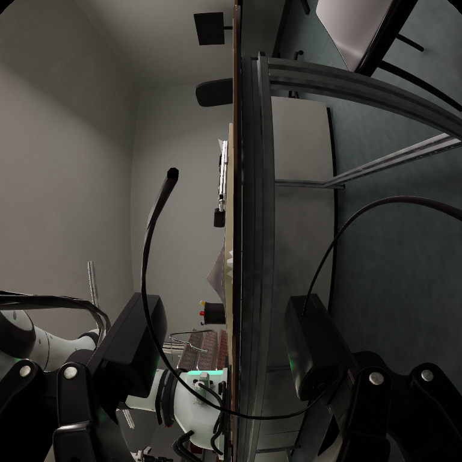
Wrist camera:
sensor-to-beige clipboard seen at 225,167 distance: 17.2 centimeters.
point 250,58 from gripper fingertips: 33.6 centimeters.
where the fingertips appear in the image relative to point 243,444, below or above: Above.
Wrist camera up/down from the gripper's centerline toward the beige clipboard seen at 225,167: Up.
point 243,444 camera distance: 29.3 centimeters.
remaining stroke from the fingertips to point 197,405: 12.0 centimeters.
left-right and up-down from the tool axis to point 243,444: Right by 2.9 centimeters and down by 43.7 centimeters.
